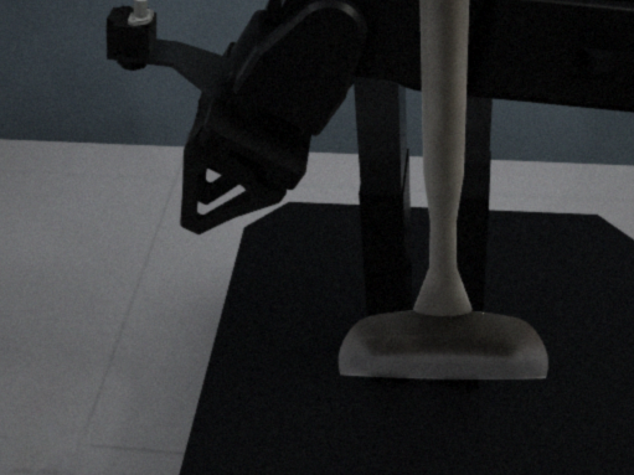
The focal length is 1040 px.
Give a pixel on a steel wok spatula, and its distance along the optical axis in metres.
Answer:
(463, 334), 0.457 metres

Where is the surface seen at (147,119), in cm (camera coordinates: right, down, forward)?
(-34.8, -24.2, 214.2)

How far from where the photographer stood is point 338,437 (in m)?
1.358

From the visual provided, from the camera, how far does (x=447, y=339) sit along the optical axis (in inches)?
18.07

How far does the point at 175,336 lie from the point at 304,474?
22.32 inches

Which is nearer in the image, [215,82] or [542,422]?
[215,82]

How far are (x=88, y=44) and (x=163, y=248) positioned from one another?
0.426 m

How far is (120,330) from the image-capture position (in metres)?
1.845

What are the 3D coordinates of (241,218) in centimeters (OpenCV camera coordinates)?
(-14.6, -3.6, 201.8)

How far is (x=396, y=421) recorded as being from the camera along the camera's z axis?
1.368 m

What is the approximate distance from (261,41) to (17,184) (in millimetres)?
1659

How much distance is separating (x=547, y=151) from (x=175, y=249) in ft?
2.450

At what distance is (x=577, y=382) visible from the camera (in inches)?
54.65

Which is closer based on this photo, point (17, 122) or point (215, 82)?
point (215, 82)

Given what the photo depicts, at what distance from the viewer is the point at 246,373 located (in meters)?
1.441

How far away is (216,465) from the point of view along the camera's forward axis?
134.2cm

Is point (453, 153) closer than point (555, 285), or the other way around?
point (453, 153)

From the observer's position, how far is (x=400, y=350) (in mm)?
469
